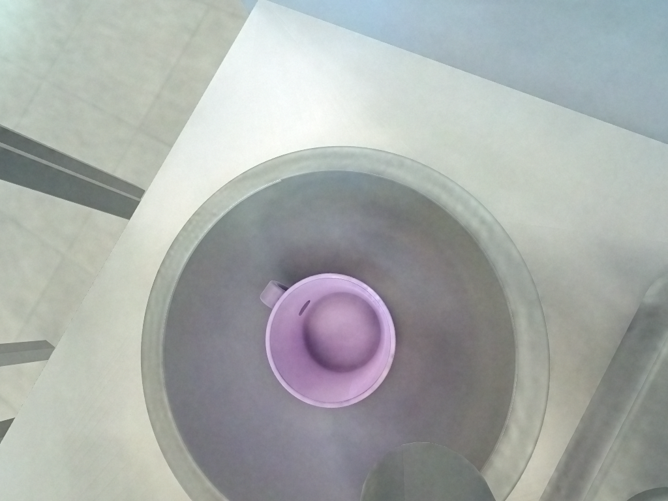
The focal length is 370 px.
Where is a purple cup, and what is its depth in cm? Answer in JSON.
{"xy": [341, 321], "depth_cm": 19.9}
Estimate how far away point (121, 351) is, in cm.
16.5
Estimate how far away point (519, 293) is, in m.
0.134
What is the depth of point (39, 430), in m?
0.168
